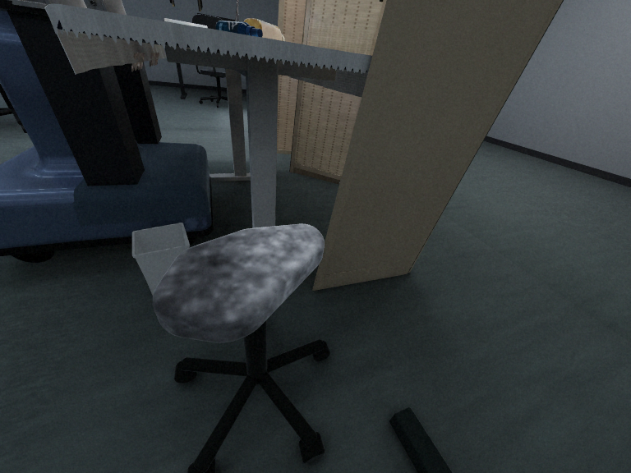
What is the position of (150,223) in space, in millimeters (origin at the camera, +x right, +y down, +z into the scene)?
(-610, -47, 895)

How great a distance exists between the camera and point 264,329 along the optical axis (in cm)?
48.0

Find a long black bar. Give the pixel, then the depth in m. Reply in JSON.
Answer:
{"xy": [401, 420], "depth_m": 0.571}

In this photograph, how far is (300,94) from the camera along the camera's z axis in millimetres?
1633

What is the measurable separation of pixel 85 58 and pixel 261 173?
1.439ft

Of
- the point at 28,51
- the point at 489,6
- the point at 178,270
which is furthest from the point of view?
the point at 28,51

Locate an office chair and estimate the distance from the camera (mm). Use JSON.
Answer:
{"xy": [218, 285], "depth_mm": 318}

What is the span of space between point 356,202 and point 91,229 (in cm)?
91.1

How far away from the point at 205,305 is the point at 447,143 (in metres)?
0.75

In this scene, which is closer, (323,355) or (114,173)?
(323,355)

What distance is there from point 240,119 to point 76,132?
0.90 m

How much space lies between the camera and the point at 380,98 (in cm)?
55.4

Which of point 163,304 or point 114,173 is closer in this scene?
point 163,304

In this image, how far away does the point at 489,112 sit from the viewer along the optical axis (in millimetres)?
685

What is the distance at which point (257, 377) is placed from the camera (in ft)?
1.84

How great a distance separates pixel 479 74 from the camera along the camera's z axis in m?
0.60

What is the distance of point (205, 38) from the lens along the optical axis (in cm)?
39.7

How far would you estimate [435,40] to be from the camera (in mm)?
519

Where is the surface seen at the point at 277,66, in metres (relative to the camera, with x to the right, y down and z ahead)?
(-0.100, -0.445, 0.634)
